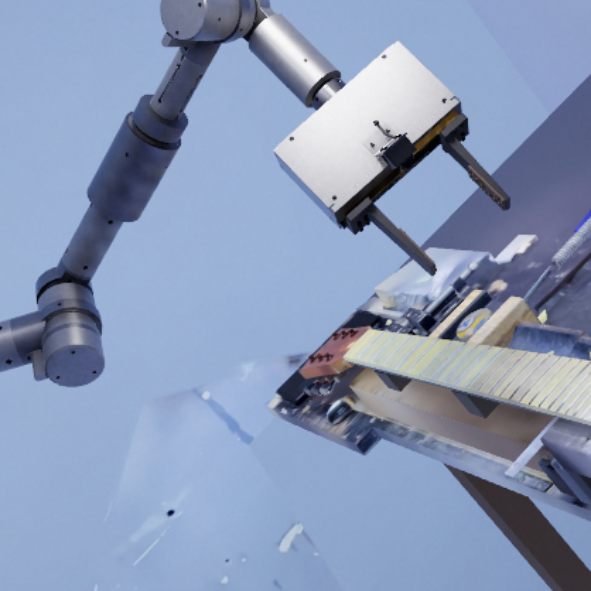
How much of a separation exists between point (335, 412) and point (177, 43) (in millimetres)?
545

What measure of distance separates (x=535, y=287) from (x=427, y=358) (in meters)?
0.191

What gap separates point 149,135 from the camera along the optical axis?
122.8 centimetres

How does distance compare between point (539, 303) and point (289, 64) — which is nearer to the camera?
point (289, 64)

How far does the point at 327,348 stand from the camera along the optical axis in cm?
156.1

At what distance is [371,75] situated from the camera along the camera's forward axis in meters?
1.147

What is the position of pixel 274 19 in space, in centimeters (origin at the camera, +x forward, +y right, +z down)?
(118.0, -1.9, -25.0)

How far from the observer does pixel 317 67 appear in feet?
3.801

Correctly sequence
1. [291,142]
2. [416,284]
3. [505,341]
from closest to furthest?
[291,142]
[505,341]
[416,284]

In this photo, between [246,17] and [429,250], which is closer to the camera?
[246,17]

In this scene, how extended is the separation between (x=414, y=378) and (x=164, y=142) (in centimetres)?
33.4

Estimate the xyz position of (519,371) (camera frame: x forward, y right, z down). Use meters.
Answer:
(1.118, 0.194, 0.065)

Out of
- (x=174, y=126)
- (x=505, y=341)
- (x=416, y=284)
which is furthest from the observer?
(x=416, y=284)

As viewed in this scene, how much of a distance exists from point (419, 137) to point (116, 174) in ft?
1.010

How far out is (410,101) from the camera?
3.722 ft

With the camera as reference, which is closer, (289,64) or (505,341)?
(289,64)

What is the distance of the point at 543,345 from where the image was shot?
127.4cm

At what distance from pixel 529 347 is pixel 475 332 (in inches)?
2.64

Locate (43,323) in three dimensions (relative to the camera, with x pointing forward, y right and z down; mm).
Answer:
(1302, -254, 28)

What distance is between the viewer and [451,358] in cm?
123.1

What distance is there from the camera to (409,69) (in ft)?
3.748

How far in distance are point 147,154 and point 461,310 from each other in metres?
0.392

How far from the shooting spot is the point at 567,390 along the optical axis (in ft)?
3.401
